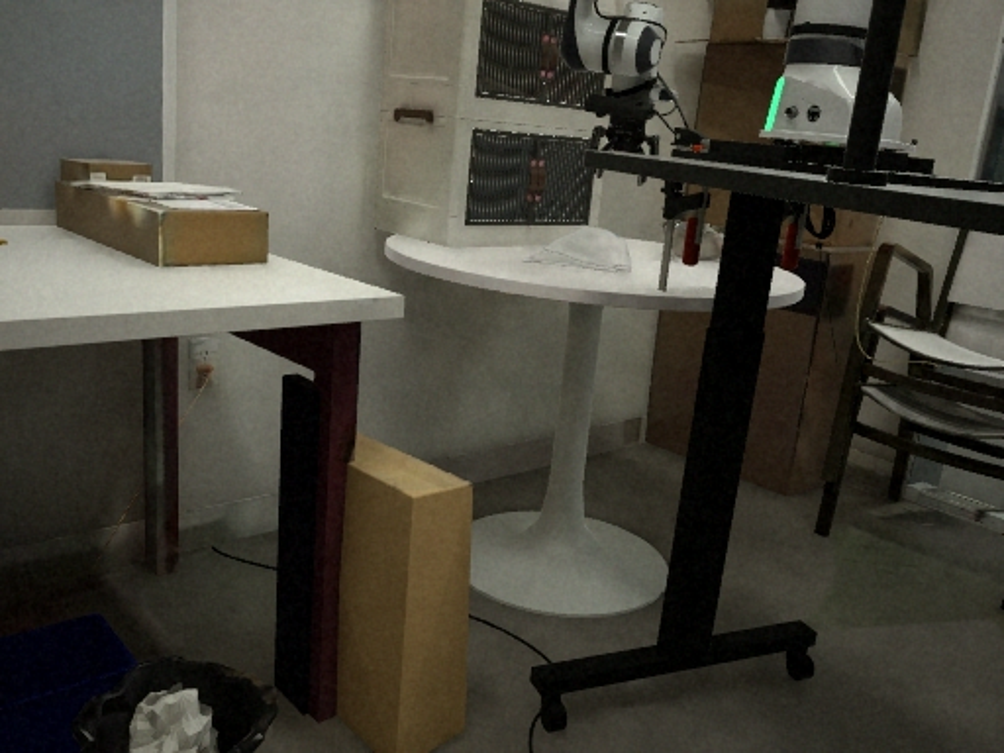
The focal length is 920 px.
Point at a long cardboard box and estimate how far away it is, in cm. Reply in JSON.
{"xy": [200, 232], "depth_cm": 140.0}
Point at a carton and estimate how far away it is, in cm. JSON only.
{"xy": [387, 632], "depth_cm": 143.3}
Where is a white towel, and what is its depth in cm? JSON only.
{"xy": [601, 255], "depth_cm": 184.9}
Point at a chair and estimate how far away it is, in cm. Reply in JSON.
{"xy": [946, 426], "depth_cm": 226.3}
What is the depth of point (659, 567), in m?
2.220
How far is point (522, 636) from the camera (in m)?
1.887
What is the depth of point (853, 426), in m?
2.449
